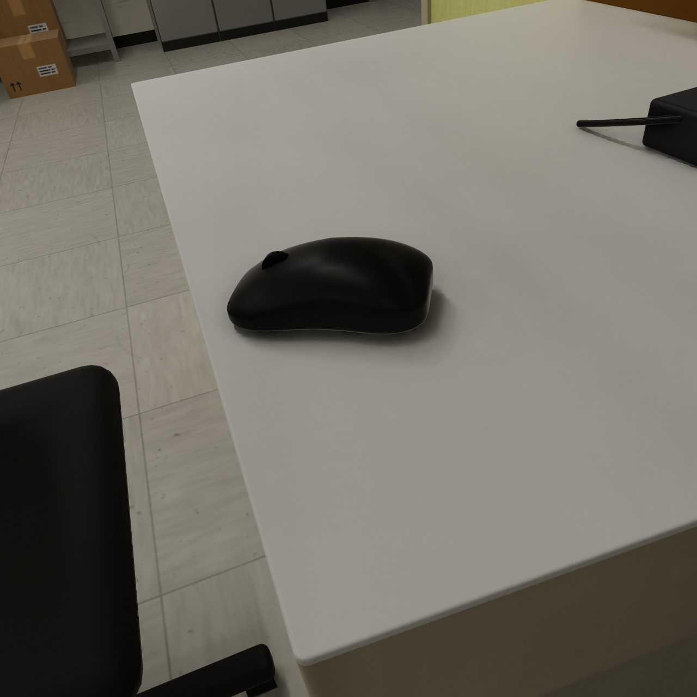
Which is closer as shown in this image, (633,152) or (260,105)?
(633,152)

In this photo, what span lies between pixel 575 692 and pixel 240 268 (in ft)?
1.54

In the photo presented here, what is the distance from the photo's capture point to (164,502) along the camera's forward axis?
3.603ft

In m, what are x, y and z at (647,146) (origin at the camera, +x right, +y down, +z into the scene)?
(0.226, -0.153, 0.446)

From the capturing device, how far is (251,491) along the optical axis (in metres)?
0.24

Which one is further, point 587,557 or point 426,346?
point 426,346

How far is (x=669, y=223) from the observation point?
0.36 m

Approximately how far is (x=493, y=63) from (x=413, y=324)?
0.49 meters

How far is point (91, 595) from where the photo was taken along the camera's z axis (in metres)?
0.43

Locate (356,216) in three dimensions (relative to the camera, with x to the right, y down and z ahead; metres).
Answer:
(0.006, -0.092, 0.410)

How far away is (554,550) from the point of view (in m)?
0.20

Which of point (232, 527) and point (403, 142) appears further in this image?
point (232, 527)

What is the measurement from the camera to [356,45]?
2.592ft

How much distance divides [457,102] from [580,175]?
7.72 inches

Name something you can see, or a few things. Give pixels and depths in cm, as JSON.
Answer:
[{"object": "desk mouse", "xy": [353, 281], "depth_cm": 28.8}]

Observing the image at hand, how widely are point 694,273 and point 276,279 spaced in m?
0.22

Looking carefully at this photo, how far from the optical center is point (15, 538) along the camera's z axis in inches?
18.65

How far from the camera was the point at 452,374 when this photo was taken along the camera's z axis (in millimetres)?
277
